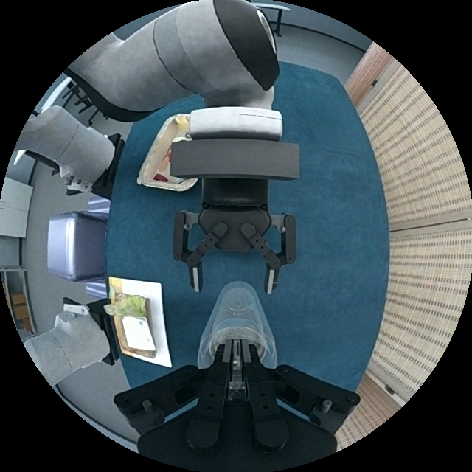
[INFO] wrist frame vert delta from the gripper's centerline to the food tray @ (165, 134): up 13 inches
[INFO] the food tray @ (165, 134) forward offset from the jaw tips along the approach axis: 6 inches
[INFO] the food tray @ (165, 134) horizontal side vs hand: left
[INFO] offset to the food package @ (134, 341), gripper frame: left 8 inches, down 4 inches, forward 6 inches
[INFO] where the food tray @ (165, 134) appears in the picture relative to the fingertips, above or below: above
